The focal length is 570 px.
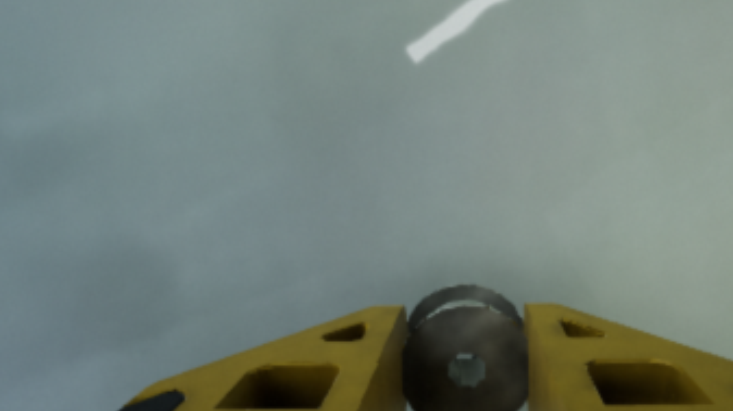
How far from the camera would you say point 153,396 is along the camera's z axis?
70mm

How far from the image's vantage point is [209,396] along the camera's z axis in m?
0.07

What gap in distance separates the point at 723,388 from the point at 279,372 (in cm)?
5.1

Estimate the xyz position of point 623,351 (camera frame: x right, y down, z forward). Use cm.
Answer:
(3.3, 1.9, 6.8)

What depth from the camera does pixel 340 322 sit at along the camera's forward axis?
0.09 meters

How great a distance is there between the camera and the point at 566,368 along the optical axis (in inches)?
2.58

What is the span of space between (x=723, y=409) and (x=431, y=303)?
0.158ft

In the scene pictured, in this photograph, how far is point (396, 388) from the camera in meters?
0.09

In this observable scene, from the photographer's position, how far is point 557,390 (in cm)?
6.2

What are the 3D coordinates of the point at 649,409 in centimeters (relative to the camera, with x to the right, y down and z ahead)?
(2.9, 2.1, 5.6)

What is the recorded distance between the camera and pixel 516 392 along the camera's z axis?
3.49 inches

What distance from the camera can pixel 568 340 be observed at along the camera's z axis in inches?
2.85
